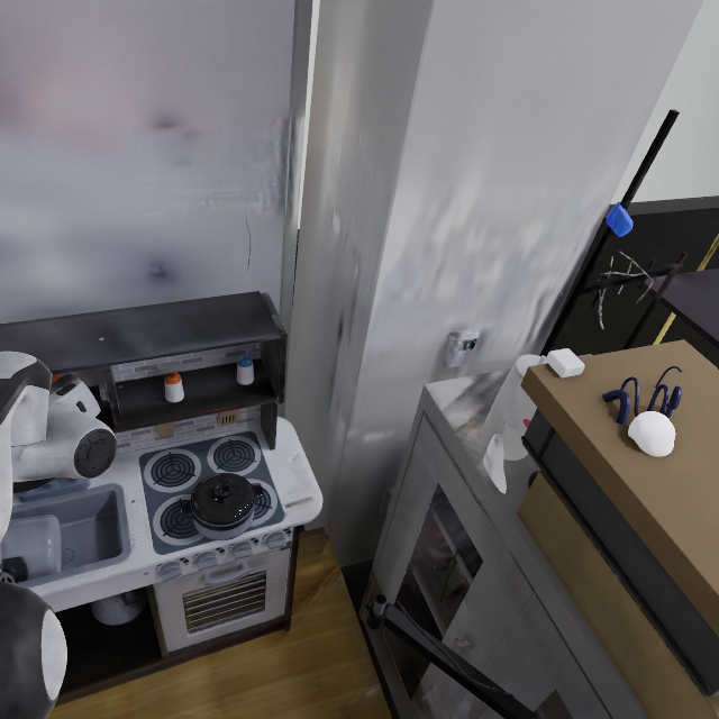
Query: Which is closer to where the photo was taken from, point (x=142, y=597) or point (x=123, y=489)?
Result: Point (x=123, y=489).
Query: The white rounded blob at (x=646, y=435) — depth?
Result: Around 30.9 inches.
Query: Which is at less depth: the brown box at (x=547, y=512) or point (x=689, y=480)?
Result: Point (x=689, y=480).
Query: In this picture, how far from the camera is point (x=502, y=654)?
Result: Around 43.5 inches.
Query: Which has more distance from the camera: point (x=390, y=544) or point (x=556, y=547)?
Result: Point (x=390, y=544).
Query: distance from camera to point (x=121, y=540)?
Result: Around 43.7 inches.
